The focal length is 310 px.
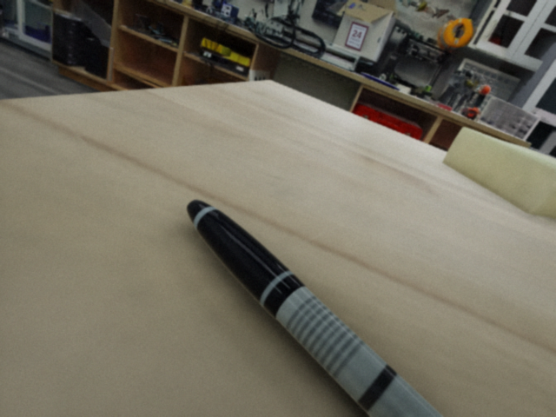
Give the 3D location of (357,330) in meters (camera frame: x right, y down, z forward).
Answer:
(0.024, 0.038, 0.097)

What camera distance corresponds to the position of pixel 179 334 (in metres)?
0.07

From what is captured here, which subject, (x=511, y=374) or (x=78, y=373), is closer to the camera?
(x=78, y=373)

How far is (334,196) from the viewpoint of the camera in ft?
0.61

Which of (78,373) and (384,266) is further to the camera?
(384,266)

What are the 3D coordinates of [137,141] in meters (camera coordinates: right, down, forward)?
(-0.071, -0.034, 0.159)

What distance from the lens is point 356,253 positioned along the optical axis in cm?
13.7

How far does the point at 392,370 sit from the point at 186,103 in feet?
0.77

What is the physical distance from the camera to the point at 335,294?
0.11 meters

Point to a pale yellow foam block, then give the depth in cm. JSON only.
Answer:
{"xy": [529, 182], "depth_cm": 33.1}

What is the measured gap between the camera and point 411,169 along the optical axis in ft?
1.05

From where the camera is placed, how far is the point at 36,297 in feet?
0.23

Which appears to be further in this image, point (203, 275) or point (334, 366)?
point (203, 275)

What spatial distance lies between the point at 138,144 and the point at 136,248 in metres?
0.08

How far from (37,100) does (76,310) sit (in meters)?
0.14

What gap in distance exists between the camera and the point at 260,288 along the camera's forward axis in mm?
87

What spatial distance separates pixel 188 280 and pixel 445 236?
0.16 m

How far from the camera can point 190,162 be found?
0.520 ft
